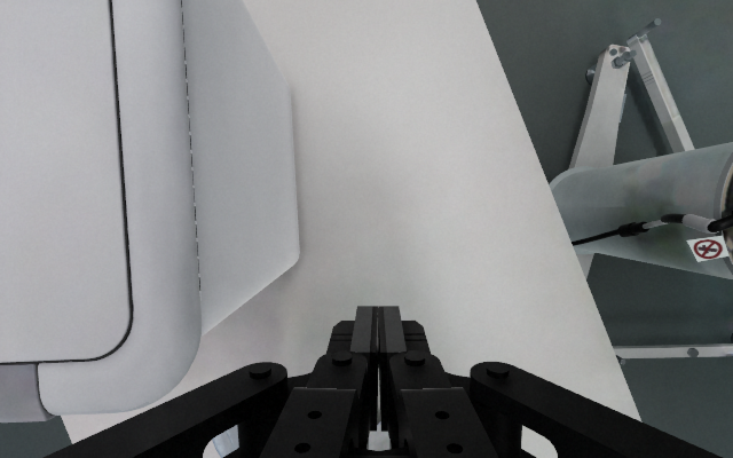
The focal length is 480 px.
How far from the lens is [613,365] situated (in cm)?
50.9

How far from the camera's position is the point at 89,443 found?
0.084 meters

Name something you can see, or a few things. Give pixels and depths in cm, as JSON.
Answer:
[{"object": "levelling bar", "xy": [665, 353], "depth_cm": 113.9}]

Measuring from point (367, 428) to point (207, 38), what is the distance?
0.202 meters

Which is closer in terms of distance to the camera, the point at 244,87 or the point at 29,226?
the point at 29,226

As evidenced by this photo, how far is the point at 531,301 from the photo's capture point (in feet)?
1.672

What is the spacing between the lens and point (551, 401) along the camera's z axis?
9.5 cm

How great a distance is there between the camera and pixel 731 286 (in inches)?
48.66

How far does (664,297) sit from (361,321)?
1.356 meters

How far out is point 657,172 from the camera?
27.96 inches

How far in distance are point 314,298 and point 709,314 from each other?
47.19 inches

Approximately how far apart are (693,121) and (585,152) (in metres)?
0.342

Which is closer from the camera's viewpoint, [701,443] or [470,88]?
[470,88]

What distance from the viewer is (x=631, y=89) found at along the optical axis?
1.228m

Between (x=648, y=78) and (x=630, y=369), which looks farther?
(x=630, y=369)

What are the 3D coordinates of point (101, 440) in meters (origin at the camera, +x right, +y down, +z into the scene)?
(-0.047, 0.037, 0.085)

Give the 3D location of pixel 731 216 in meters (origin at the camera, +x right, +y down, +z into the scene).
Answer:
(0.376, -0.012, 0.493)

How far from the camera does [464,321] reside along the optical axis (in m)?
0.513
